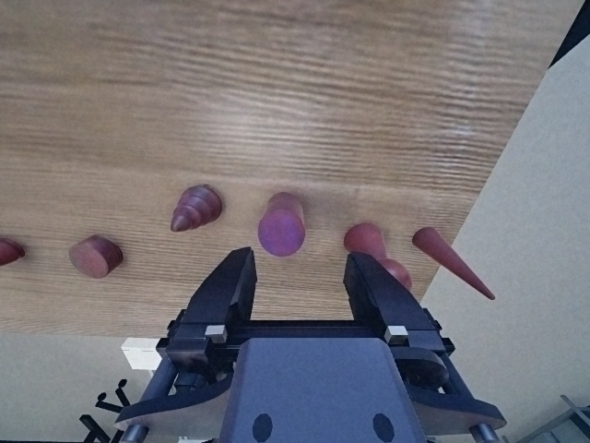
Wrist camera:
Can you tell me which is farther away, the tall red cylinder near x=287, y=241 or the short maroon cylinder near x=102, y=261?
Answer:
short maroon cylinder
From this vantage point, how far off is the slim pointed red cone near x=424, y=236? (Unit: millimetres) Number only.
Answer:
181
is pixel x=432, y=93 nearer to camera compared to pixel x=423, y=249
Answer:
Yep.
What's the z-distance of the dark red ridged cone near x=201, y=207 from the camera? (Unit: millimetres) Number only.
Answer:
149
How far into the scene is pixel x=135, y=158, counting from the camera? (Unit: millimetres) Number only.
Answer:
156
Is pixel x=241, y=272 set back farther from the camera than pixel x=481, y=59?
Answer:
Nope.
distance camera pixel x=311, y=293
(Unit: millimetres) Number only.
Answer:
226
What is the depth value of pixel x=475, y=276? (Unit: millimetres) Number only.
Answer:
139
